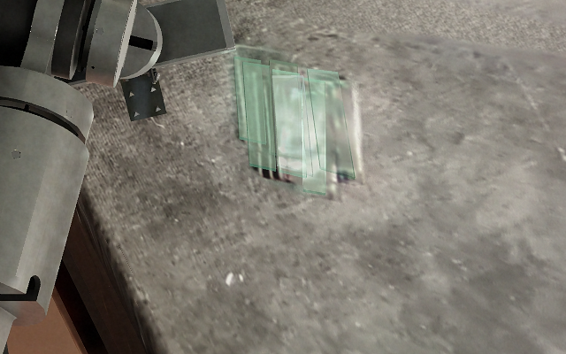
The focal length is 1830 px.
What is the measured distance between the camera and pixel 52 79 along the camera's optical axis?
3.487ft

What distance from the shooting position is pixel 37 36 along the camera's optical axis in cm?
108.4

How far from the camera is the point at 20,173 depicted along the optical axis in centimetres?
103.3

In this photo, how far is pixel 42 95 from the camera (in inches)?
41.62

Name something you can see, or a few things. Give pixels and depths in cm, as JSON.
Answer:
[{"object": "glass strip", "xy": [299, 153], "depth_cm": 155.2}]

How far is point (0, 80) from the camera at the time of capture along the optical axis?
41.68 inches

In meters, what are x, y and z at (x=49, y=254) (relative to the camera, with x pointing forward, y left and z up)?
(1.039, 0.133, -0.044)

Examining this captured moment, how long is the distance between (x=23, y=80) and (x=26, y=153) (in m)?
0.05

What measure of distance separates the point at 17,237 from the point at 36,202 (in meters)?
0.03

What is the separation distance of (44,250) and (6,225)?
28mm

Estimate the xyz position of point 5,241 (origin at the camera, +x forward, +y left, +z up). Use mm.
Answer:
(1018, 155, -36)

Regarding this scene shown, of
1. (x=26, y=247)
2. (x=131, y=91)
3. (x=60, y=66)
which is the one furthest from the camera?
(x=131, y=91)

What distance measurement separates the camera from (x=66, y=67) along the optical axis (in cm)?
109.9

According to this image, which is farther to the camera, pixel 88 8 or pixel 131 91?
pixel 131 91

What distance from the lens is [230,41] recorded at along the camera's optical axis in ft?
4.13

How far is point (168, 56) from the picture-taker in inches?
49.57

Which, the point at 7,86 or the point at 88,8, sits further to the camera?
the point at 88,8

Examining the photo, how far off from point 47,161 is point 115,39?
3.63 inches
